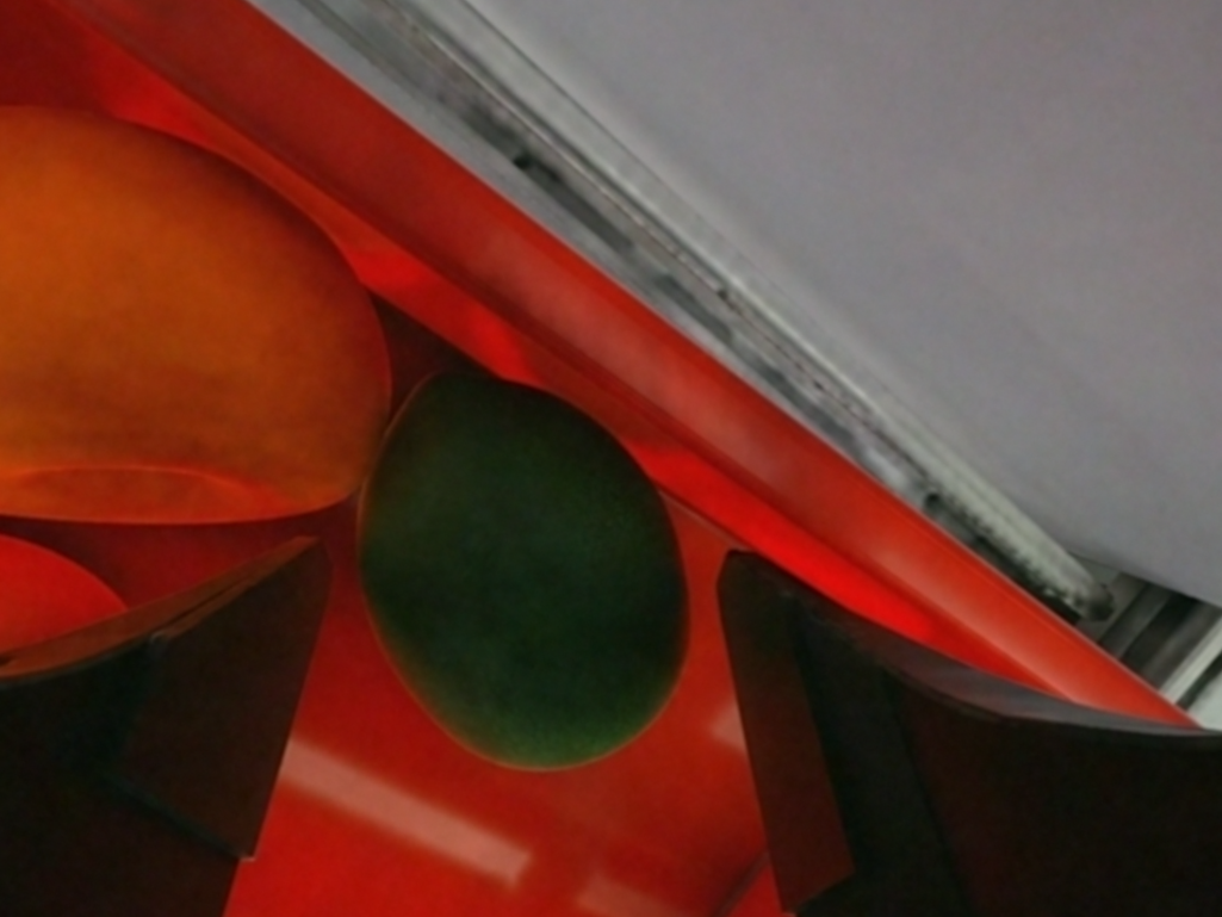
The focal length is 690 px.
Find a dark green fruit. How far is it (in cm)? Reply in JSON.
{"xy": [472, 594], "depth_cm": 11.6}
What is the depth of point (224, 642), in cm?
10.3
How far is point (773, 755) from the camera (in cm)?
11.8
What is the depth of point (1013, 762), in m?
0.064
